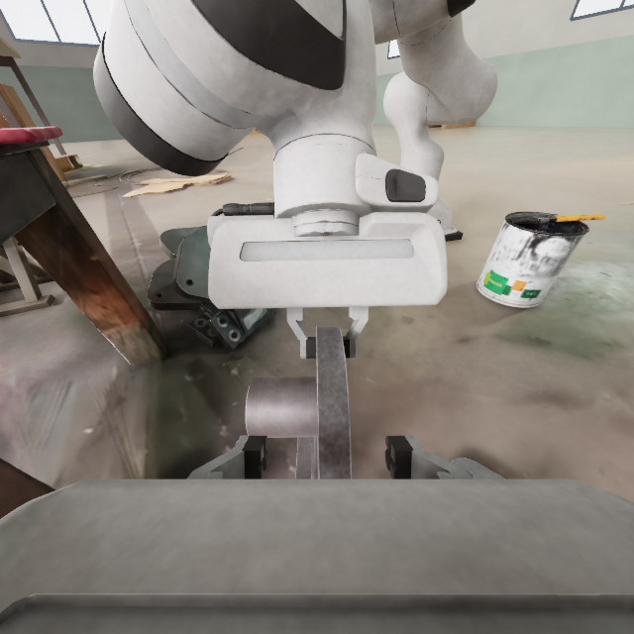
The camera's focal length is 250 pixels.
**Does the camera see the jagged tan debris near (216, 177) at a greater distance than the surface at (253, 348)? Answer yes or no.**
yes

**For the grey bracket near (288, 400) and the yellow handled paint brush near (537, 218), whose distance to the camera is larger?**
the yellow handled paint brush

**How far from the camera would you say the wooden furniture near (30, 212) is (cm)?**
21.4 cm

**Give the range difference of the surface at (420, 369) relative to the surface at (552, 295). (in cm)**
-14.5 cm

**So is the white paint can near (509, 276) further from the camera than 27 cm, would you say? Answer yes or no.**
yes

